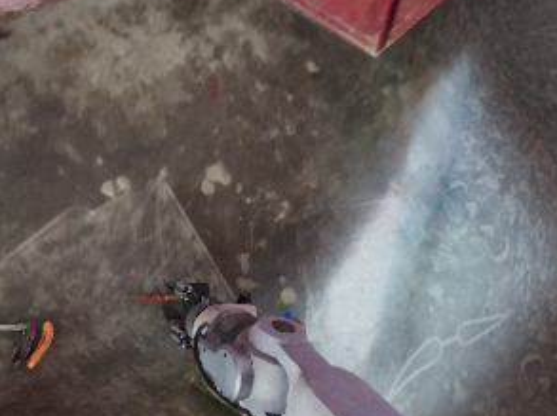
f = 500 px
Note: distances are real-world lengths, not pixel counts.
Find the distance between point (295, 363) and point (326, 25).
Roughly 69.0 cm

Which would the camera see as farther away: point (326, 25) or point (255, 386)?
Point (326, 25)

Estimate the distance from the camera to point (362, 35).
Roughly 94.9 cm

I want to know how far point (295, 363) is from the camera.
Roughly 45.8 cm

